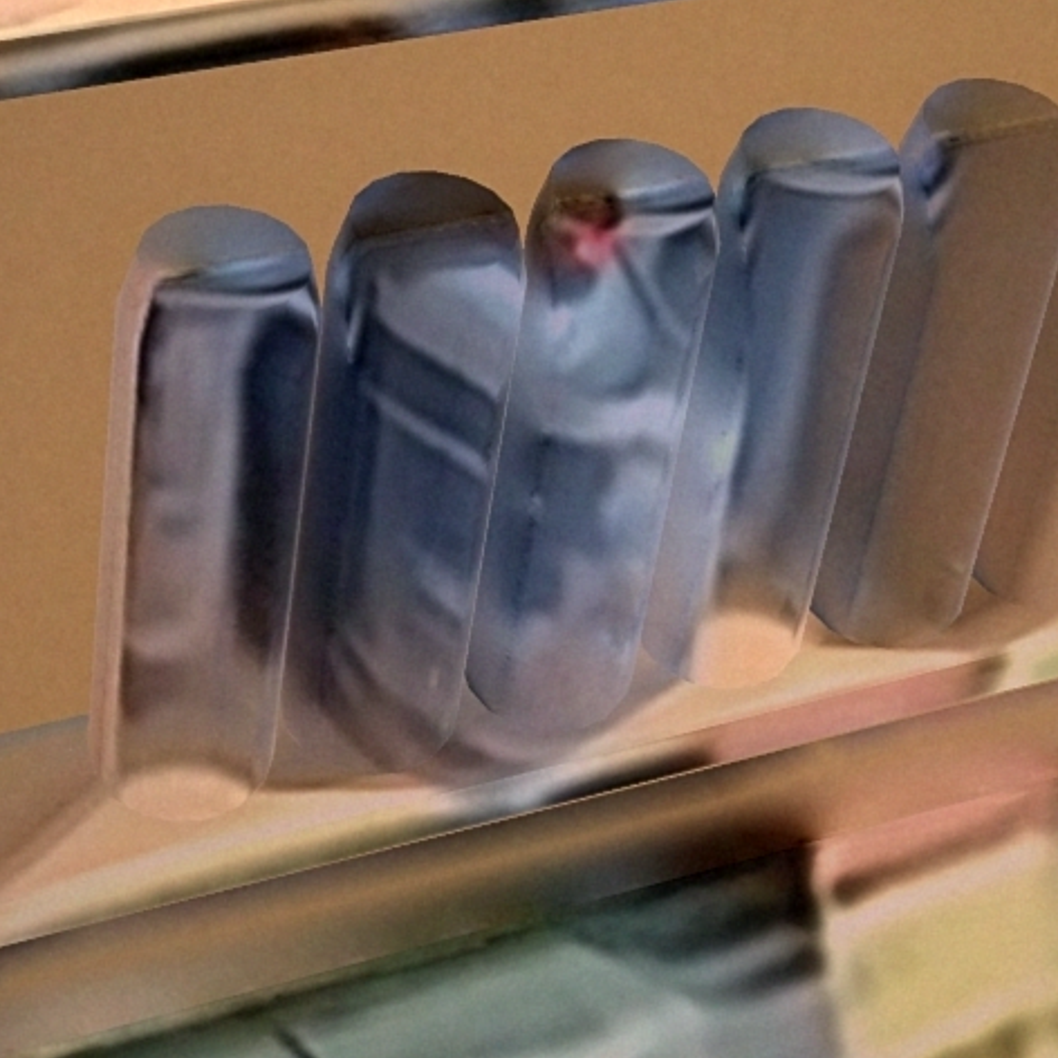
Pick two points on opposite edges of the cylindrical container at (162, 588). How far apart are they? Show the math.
True size ~ 6.3 cm
Edge pixels: (103, 506), (300, 519)
Apparent size = sqrt((300 - 103)**2 + (519 - 506)**2) = 197 px
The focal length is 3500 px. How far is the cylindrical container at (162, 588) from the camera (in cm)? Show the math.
Depth = focal length * true size / apparent size = 3500 * 6.3 / 197 = 111.9 cm
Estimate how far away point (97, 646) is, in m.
1.16
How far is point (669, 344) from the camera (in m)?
1.14
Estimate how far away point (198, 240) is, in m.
1.07
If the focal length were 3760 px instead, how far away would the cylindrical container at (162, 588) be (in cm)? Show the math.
Depth = focal length * true size / apparent size = 3760 * 6.3 / 197 = 120.2 cm
